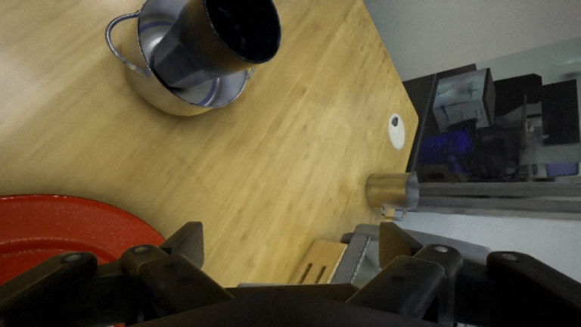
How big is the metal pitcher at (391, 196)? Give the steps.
True size ~ 10.7 cm
Edge pixels: (366, 197), (418, 196)
Size in pixels = sqrt((418 - 366)**2 + (197 - 196)**2) = 52 px
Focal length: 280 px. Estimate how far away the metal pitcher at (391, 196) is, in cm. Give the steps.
Depth = focal length * true size / size in pixels = 280 * 10.7 / 52 = 57.6 cm
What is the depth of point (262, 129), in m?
0.406
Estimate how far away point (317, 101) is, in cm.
49.9
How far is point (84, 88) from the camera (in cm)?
25.9
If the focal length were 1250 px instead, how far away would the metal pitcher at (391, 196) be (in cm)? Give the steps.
Depth = focal length * true size / size in pixels = 1250 * 10.7 / 52 = 257.2 cm
